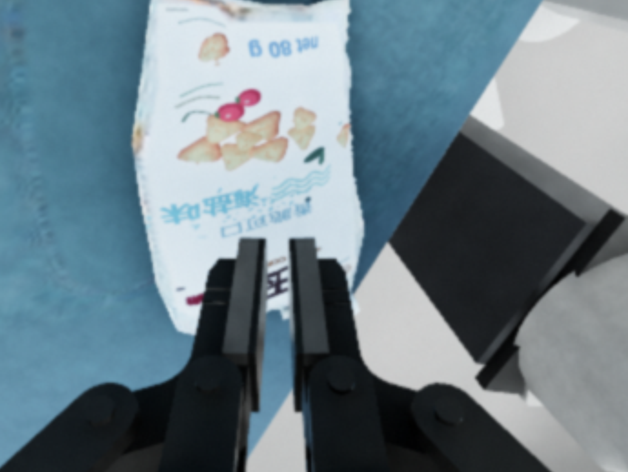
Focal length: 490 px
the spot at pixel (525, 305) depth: 0.39 m
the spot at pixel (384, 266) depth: 1.33 m
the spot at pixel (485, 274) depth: 0.42 m
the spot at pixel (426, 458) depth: 0.09 m
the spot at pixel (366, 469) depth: 0.08 m
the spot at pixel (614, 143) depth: 1.32 m
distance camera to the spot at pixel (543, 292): 0.38 m
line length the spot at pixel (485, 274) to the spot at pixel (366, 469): 0.37 m
